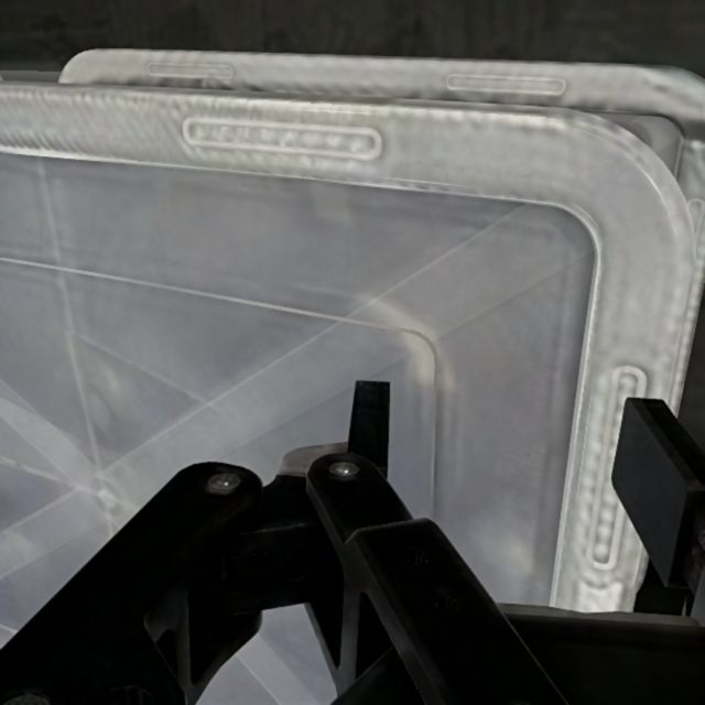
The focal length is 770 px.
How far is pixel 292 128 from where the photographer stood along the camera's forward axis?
0.957 ft

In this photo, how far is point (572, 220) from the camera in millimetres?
268

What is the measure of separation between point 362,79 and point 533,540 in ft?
1.318

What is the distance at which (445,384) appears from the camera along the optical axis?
1.027 ft

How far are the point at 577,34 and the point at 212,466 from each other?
0.810 m

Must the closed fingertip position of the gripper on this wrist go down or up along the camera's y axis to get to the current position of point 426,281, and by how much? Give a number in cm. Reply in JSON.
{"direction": "up", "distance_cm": 4.3}

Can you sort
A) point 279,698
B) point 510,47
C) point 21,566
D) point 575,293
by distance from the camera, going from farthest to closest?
point 510,47 > point 21,566 > point 279,698 > point 575,293

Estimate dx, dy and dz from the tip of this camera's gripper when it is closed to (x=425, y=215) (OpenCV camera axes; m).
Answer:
(-0.005, -0.067, 0.117)

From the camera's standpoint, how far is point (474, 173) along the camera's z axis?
0.883ft

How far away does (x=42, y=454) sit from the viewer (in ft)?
1.502

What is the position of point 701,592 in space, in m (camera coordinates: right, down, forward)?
(0.052, 0.036, 0.117)

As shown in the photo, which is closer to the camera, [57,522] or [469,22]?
[57,522]

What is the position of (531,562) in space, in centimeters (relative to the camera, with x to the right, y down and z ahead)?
(7.6, 8.9, 32.8)

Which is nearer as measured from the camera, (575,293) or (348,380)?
(575,293)

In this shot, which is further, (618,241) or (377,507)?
(618,241)

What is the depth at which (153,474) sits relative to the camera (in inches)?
16.63

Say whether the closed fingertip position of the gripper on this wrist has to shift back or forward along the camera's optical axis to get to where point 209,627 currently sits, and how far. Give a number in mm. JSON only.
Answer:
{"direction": "back", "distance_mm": 51}

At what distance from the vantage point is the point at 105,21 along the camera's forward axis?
41.33 inches

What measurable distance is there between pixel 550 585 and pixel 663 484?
203 millimetres

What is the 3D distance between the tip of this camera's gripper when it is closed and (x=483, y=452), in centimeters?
14.9

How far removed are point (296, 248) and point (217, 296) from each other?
4.9cm

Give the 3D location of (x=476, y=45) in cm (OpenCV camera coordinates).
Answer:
(13.7, -33.8, 85.4)

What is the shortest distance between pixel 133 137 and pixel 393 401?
0.156 metres

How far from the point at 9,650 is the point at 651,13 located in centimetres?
85.0

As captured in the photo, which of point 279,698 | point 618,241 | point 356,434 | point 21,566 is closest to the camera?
point 356,434

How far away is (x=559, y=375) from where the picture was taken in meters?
0.291

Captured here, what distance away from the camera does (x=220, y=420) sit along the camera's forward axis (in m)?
0.381
